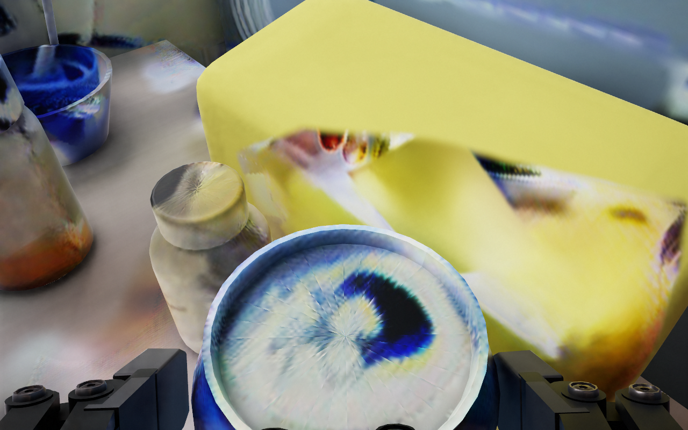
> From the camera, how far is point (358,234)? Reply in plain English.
Point (358,234) sits about 122mm away.
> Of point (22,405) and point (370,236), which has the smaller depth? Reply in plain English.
Point (22,405).
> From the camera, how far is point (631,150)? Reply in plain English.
Roughly 169mm from the viewpoint.
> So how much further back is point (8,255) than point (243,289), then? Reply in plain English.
It's 126mm deeper.
